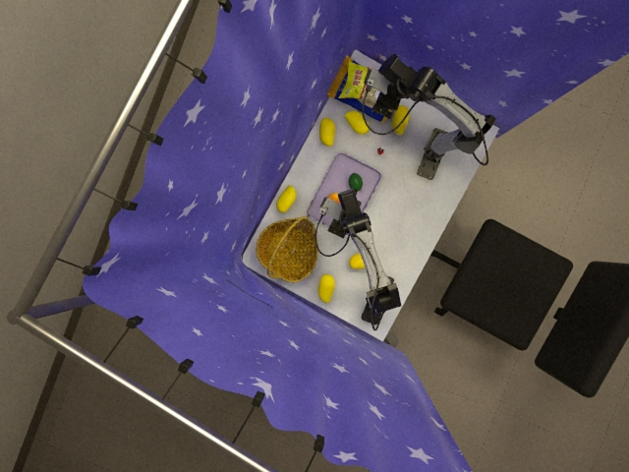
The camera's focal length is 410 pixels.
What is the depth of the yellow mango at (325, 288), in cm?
164.0
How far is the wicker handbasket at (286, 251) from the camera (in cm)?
161.4
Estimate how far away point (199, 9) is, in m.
2.48
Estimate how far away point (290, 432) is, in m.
2.42
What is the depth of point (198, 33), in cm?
247.9
